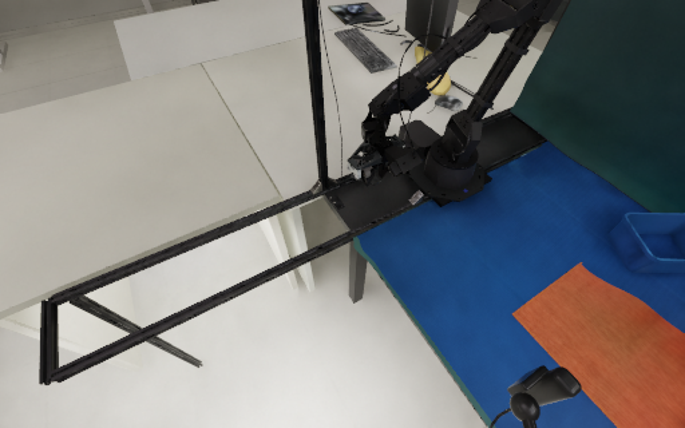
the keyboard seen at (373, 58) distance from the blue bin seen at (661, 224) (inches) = 43.9
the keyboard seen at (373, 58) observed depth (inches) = 51.9
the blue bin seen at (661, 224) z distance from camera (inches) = 28.4
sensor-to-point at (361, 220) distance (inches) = 31.3
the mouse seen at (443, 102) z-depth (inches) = 43.5
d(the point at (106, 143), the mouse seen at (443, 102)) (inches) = 46.4
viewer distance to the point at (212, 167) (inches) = 37.0
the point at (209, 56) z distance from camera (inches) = 54.0
